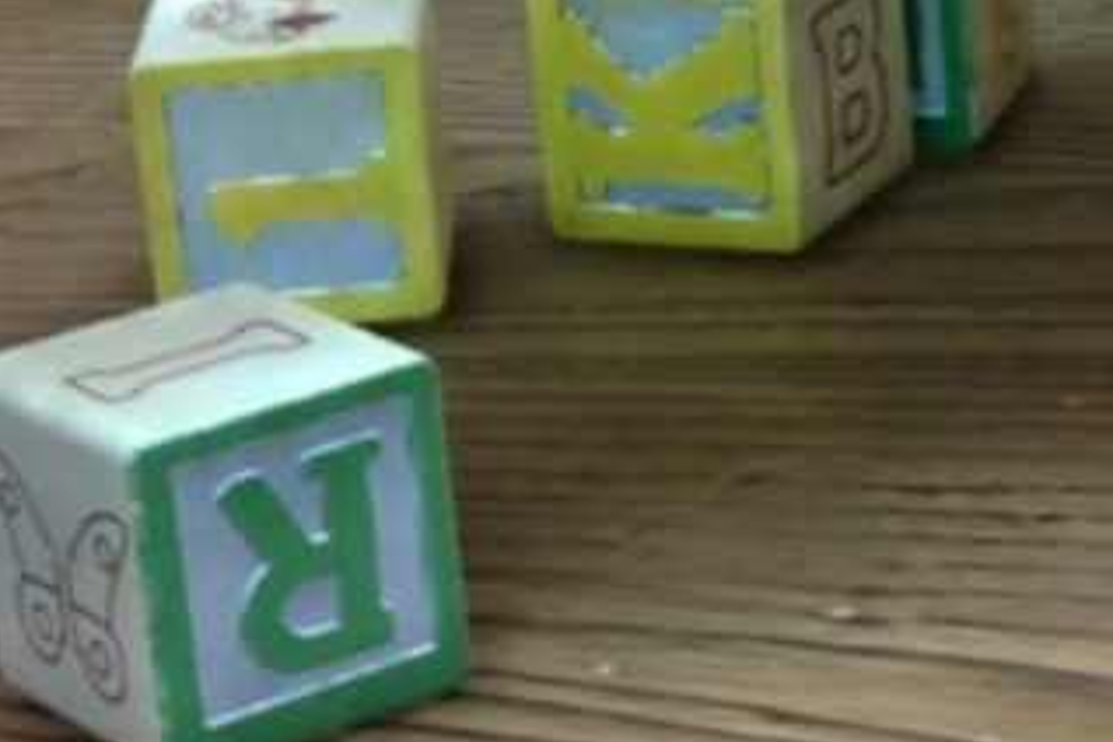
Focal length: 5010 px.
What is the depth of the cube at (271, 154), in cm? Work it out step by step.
Physical span ≈ 3.3 cm
Edge pixels: (140, 167), (443, 138)
Span in the image = √((443 − 140)² + (167 − 138)²) = 304 px
Depth = focal length × physical span ÷ span in the image = 5010 × 3.3 ÷ 304 = 54.4 cm
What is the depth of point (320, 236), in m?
0.512
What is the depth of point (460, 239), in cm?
54.0
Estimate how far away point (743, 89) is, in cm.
51.9
